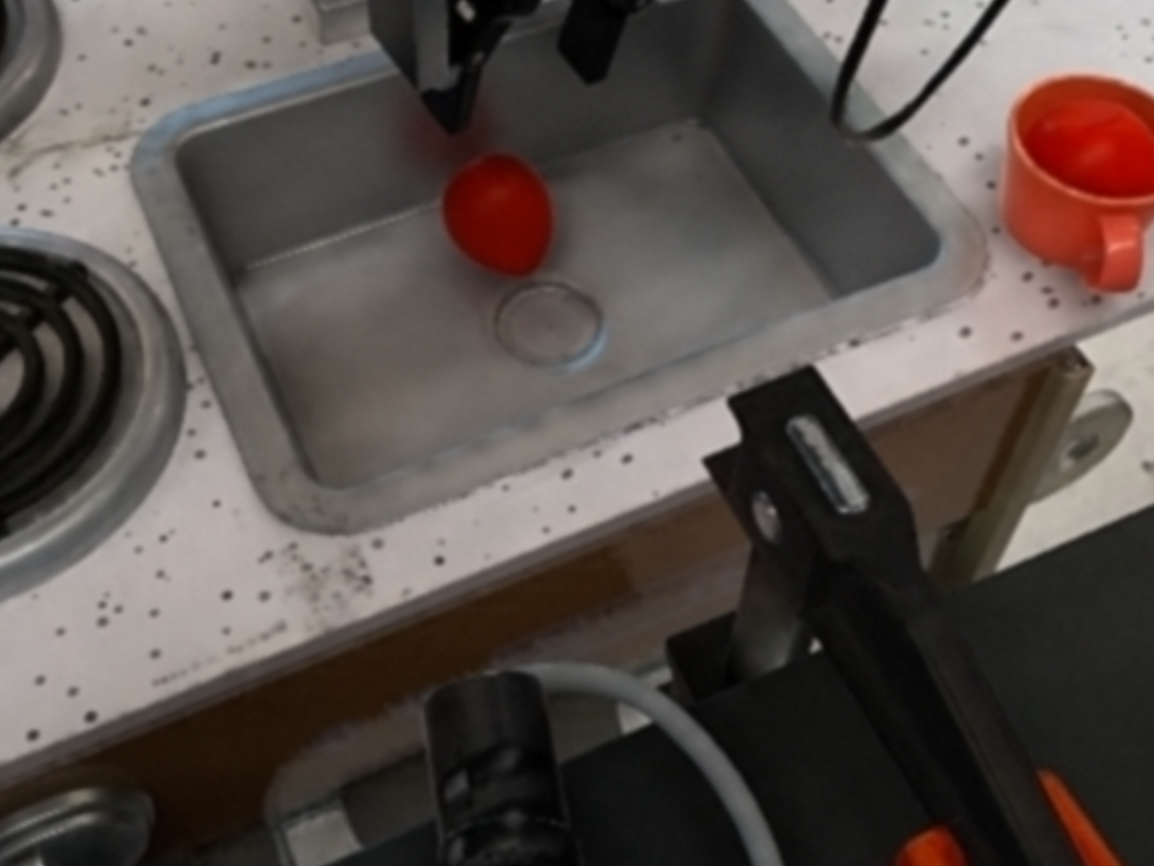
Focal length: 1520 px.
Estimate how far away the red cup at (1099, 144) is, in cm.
50.9
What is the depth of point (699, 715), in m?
0.257
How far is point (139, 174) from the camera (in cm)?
52.4
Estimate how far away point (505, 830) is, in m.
0.203
